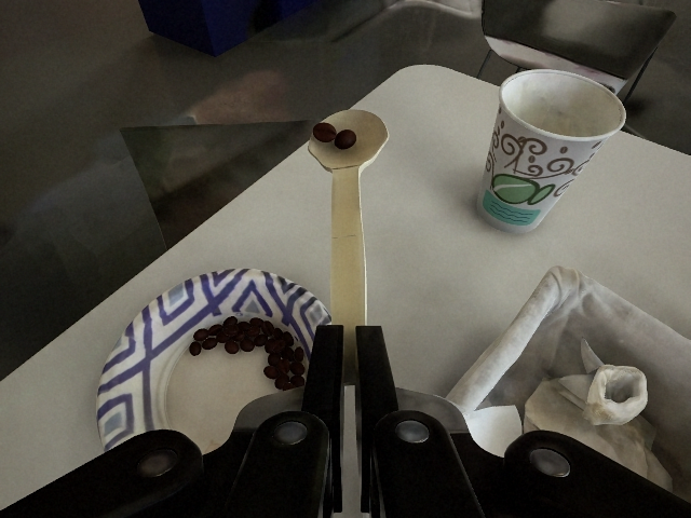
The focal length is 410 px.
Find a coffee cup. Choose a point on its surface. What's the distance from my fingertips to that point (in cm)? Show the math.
Where the fingertips would meet: pixel (348, 360), depth ≈ 10.8 cm
Coffee cup: pixel (549, 111), depth ≈ 34.2 cm
Ahead = object depth - fingertip depth = 34.2 - 10.8 = 23.4 cm
Right of the fingertips ≈ 17.1 cm
Down from the fingertips ≈ -15.1 cm
Total distance = sqrt(ahead^2 + right^2 + down^2) = sqrt(23.4^2 + 17.1^2 + (-15.1)^2) = 32.7 cm
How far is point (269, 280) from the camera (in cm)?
29.2
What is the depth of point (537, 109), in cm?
34.3
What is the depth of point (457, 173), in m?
0.417
